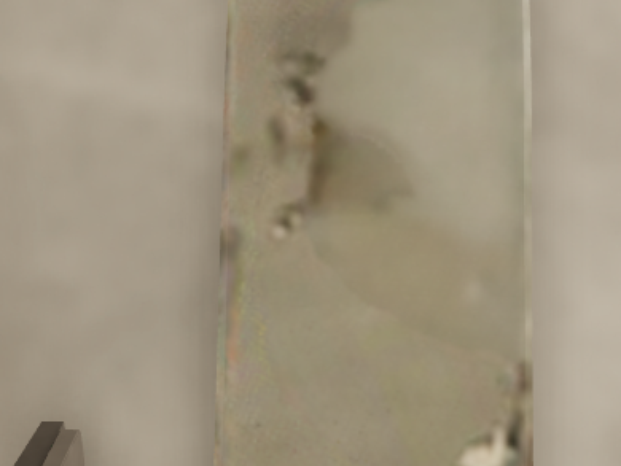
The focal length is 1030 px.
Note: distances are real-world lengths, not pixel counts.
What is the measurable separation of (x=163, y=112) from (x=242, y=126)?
0.031m

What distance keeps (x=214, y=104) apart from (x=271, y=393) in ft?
0.196

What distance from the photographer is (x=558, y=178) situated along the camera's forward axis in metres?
0.192

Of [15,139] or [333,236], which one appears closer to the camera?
[333,236]

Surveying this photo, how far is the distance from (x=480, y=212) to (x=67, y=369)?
0.080 m

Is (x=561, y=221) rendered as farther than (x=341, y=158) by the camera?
Yes

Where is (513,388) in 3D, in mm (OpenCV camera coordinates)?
(32, 25, 164)

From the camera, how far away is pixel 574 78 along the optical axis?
19.4 cm

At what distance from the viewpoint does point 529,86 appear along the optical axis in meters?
0.170

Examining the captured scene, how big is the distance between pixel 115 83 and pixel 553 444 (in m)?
0.105

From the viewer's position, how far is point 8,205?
19.4 centimetres

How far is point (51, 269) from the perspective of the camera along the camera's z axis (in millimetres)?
191

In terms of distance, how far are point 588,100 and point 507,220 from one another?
4.1cm

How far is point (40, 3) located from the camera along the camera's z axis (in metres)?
0.200

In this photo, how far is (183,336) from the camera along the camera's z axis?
0.622 ft

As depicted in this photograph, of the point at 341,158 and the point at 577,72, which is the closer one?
the point at 341,158

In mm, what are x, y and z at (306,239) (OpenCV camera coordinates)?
(-1, 1, 168)

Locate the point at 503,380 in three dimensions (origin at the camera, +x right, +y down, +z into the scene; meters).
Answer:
(0.031, 0.024, 0.164)

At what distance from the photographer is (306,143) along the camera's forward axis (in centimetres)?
17.0

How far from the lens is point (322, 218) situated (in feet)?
0.552

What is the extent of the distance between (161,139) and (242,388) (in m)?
0.054
